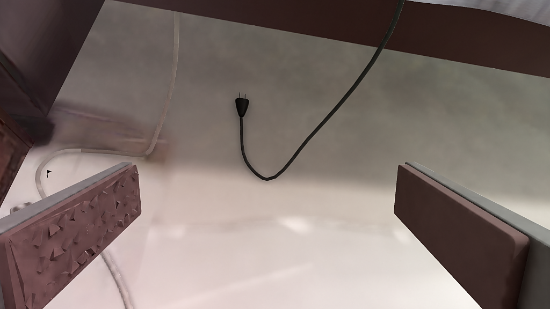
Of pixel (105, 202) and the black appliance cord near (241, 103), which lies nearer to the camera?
Of the black appliance cord near (241, 103) and pixel (105, 202), the one nearer the lens is pixel (105, 202).

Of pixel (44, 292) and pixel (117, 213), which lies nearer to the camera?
Of pixel (117, 213) and pixel (44, 292), the one nearer the lens is pixel (44, 292).

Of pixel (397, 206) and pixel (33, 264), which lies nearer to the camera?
Of pixel (33, 264) and pixel (397, 206), the one nearer the lens is pixel (33, 264).

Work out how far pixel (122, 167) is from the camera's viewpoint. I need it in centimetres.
The distance from the camera to pixel (122, 167) is 10.2 cm.

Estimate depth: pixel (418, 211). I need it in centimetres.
Pixel (418, 211) has a depth from the camera of 9.2 cm.

